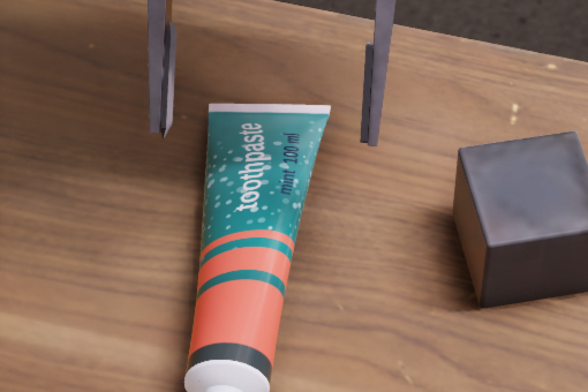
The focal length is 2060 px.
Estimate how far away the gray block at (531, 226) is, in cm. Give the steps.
Physical size ~ 7.1 cm
Edges: (518, 139), (543, 298)
Size in the image = sqrt((543 - 518)**2 + (298 - 139)**2) = 161 px
Distance from the camera = focal length * physical size / size in the image = 2060 * 7.1 / 161 = 90.8 cm
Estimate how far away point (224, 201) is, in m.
0.922
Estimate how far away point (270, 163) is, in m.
0.934
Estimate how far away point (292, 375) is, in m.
0.891
